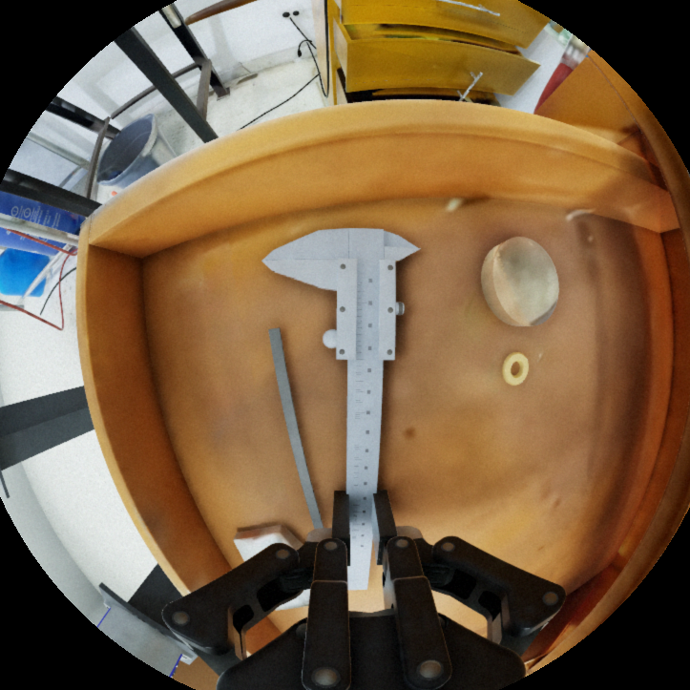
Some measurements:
Prompt: how far between the dark grey thin strip seen at (277, 352) and the silver vernier caliper seen at (364, 340)
In inches, please.
Response: 1.6 inches

Prompt: Tell me the distance between the surface at (294, 447) and the surface at (455, 135). In inches, please.
Response: 5.9 inches

Prompt: Give me the range from the camera to the silver vernier caliper seen at (364, 340). In inches, please.
Response: 4.6 inches

